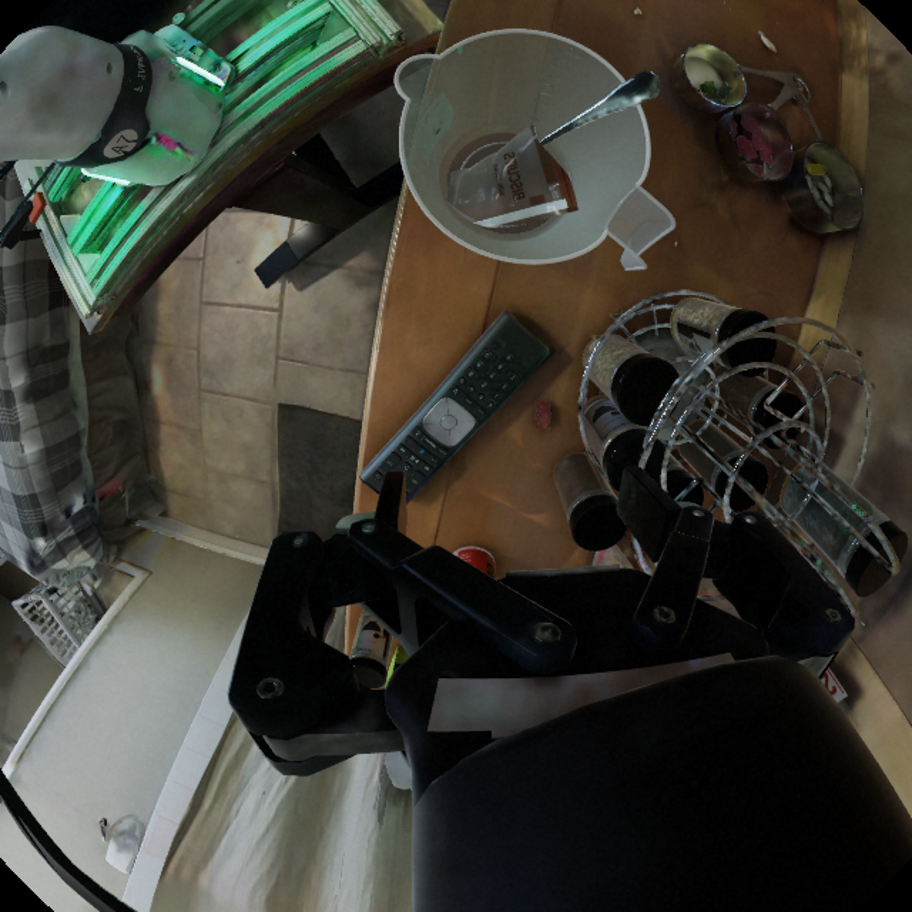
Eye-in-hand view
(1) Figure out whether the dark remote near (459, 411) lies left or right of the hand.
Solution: left
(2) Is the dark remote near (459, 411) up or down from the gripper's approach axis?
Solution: down
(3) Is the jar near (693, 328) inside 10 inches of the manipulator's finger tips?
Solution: yes
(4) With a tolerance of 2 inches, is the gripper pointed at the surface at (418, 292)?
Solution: no
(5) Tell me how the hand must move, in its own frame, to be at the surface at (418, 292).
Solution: left: 1.7 inches, up: 2.8 inches, forward: 7.3 inches
